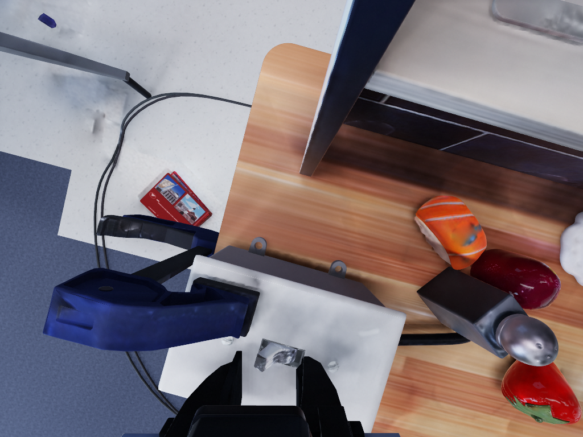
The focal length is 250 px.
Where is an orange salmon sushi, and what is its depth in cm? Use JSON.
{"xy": [458, 234], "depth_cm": 17.2}
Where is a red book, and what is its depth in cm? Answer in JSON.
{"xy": [171, 189], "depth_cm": 69.2}
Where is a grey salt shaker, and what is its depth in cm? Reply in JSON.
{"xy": [505, 329], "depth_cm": 13.3}
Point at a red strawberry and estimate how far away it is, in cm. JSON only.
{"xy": [520, 382], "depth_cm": 17.8}
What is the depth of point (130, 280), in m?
0.11
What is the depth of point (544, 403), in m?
0.17
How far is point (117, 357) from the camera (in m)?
0.74
